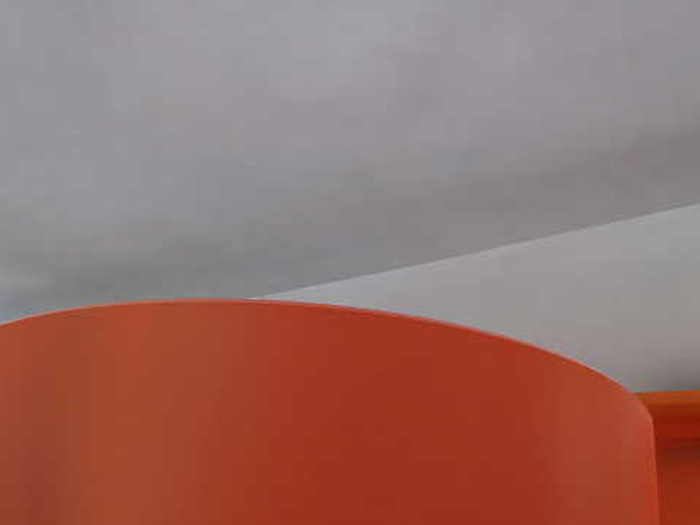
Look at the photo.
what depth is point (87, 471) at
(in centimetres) about 7.0 centimetres
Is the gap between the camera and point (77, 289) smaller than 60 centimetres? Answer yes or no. yes
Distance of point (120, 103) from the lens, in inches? about 8.9 inches
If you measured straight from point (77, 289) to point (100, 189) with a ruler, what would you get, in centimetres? about 7.8 centimetres
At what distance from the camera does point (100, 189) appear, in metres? about 0.265 metres
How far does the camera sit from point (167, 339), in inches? about 2.9 inches
